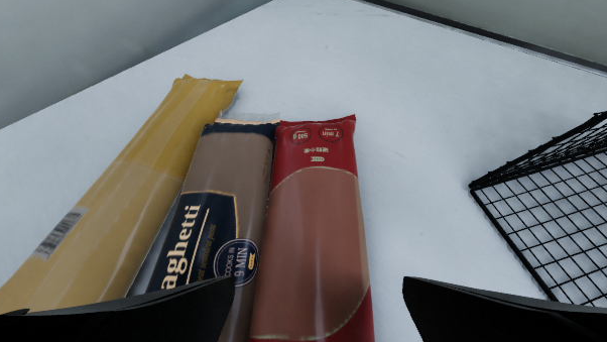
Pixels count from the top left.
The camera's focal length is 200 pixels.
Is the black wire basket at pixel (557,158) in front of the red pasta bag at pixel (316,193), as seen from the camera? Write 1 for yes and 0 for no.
0
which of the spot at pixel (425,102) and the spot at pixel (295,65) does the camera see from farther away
the spot at pixel (295,65)
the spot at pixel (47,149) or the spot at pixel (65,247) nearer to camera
the spot at pixel (65,247)
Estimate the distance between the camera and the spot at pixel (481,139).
21.0 cm
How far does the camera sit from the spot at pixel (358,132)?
22.8 cm
